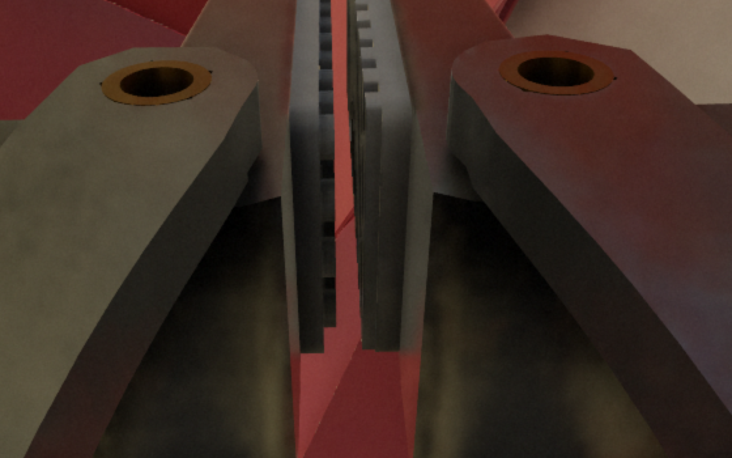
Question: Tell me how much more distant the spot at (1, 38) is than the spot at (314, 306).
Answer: 5.4 in

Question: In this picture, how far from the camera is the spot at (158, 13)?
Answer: 7.2 in

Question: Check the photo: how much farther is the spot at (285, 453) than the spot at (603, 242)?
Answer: 0.9 in

